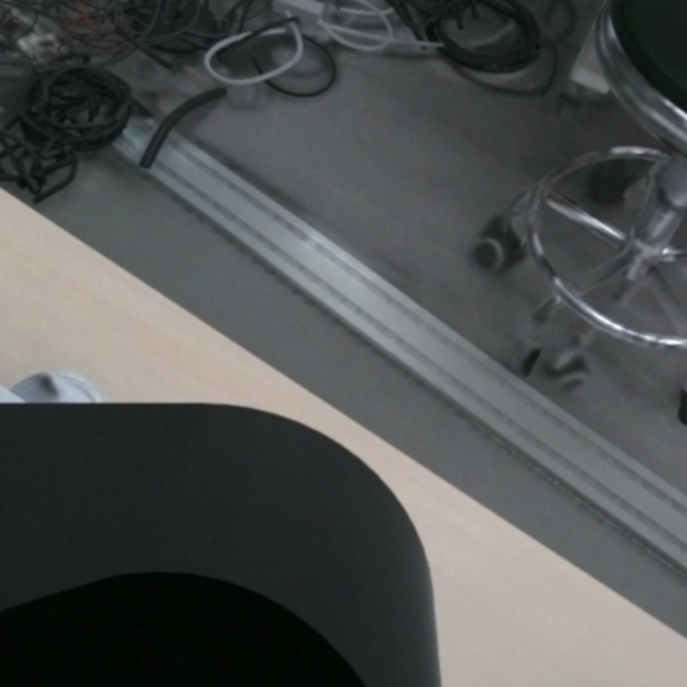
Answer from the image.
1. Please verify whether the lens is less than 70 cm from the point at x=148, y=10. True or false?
false
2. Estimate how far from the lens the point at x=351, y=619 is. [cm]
1.8 cm
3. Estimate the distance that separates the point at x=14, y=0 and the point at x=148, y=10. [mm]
200 mm
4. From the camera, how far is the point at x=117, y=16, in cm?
140.4 cm
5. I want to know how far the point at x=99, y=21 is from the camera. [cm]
141.4 cm
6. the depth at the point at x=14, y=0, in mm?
1433 mm
